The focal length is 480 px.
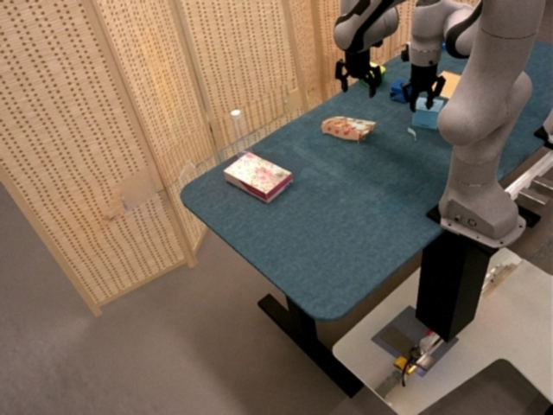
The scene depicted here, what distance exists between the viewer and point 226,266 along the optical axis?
7.454ft

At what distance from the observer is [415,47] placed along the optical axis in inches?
53.37

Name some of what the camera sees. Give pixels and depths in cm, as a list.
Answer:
- clear plastic bottle [240, 128]: 153.7 cm

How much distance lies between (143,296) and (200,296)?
0.278 metres

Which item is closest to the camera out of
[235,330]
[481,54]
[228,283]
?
[481,54]

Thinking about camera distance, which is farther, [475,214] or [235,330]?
[235,330]

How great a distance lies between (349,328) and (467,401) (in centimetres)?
49.6

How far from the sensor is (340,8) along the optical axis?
1.313m

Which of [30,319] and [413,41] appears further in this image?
[30,319]

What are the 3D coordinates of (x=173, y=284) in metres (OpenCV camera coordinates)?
(-0.482, 0.357, 2.242)

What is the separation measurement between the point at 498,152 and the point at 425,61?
0.383m

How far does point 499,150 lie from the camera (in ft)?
3.697

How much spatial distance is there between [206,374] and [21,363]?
2.716 feet

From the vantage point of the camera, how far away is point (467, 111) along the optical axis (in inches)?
39.60

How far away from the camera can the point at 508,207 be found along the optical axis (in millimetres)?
1205

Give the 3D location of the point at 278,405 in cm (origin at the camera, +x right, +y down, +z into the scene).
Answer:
(0.8, 72.8, 176.3)

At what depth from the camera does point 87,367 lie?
1.988m

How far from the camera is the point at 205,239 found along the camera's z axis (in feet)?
7.944
